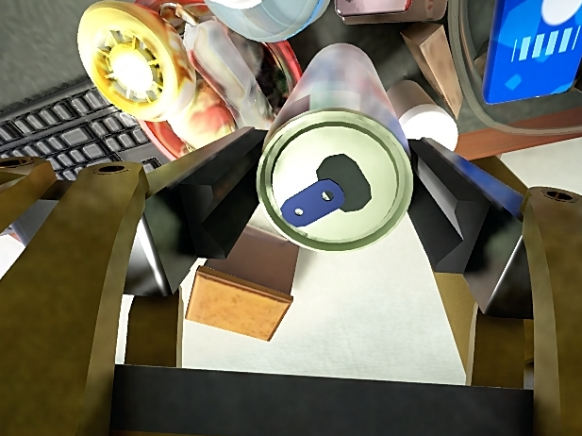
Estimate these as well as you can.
Measured against the claw, the blue rectangular pack located at x=532, y=41 lies right.
To be level with the blue rectangular pack located at x=532, y=41, the gripper must still advance 15 cm.
